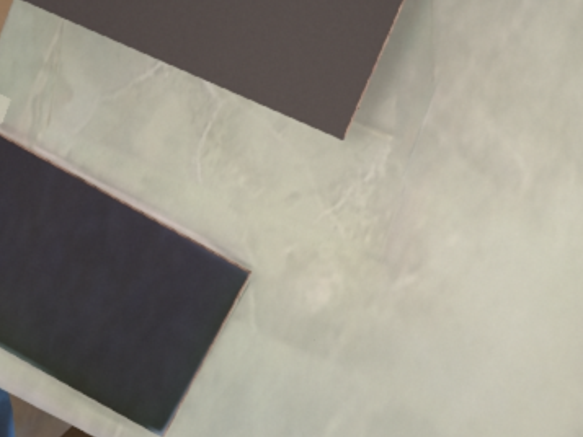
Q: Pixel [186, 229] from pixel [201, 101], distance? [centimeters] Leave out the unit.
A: 15.9
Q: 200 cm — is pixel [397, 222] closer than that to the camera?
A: Yes
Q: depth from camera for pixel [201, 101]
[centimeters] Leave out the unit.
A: 93.2
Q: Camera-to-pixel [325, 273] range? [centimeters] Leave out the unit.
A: 93.7
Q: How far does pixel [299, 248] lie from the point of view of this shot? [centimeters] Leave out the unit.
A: 93.8
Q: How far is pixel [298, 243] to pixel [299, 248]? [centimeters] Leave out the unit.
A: 0.6
